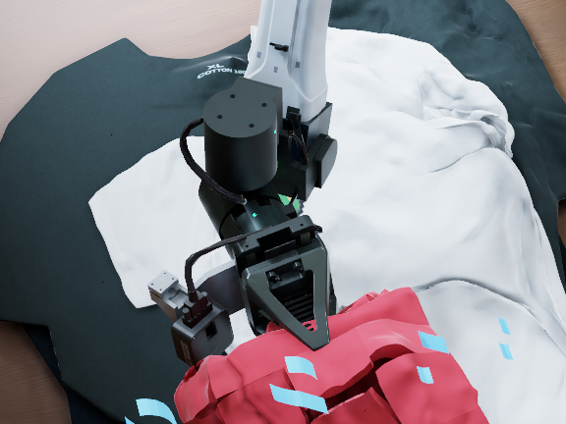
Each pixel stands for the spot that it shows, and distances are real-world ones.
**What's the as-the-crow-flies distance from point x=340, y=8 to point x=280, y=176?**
1.0 ft

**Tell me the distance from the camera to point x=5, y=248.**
7.3 ft

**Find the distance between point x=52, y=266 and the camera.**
7.3 ft

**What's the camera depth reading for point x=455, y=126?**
7.1 ft

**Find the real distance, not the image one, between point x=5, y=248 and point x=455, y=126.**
1.3 ft

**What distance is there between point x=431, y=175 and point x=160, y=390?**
1.0 ft

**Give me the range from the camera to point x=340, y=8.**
7.6 ft

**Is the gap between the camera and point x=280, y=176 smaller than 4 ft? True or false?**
False

